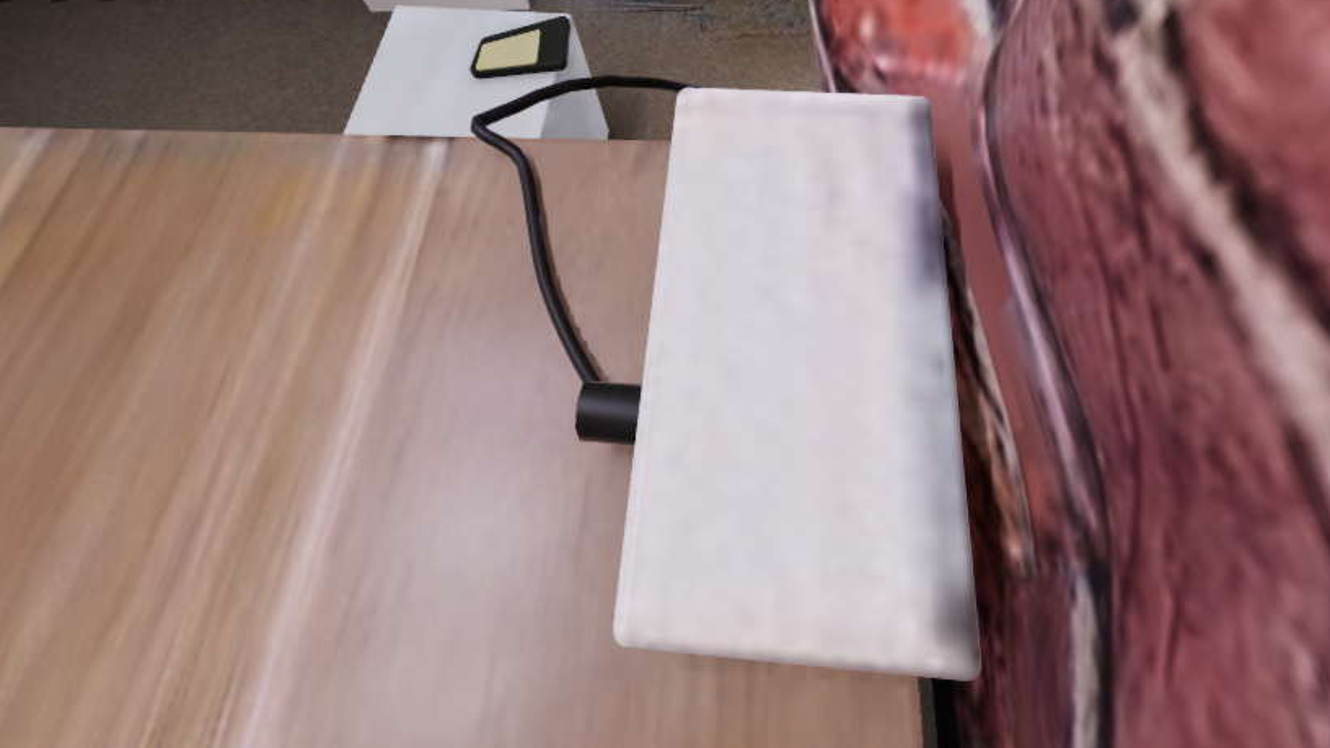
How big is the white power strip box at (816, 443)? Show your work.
Real size ≈ 13.7 cm
Edge pixels: (795, 663), (852, 94)
Size in pixels = √((852 - 795)² + (663 - 94)²) = 572 px
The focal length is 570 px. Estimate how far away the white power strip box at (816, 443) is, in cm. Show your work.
Depth = focal length · real size / size in pixels = 570 · 13.7 / 572 = 13.7 cm
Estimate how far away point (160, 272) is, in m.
0.20
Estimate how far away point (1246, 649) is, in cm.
8.1
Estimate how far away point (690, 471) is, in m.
0.12
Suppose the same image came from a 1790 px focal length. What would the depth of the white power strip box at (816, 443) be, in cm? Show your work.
Depth = focal length · real size / size in pixels = 1790 · 13.7 / 572 = 42.9 cm
